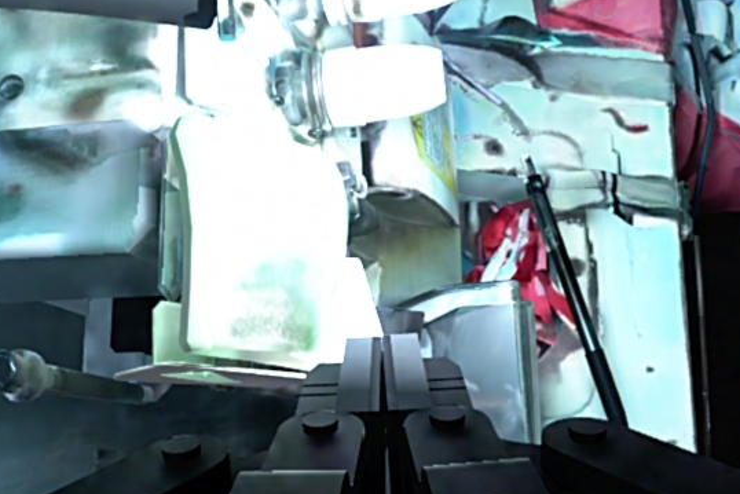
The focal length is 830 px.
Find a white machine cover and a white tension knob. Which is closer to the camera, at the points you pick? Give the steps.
White machine cover: at (260, 262), depth ≈ 18.6 cm
White tension knob: at (350, 103), depth ≈ 21.9 cm
Compare the depths: 18.6 < 21.9
Closer: white machine cover
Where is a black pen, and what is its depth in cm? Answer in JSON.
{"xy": [541, 211], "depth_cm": 38.9}
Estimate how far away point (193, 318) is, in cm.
17.4
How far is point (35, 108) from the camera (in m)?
0.211
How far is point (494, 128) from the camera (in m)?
0.408
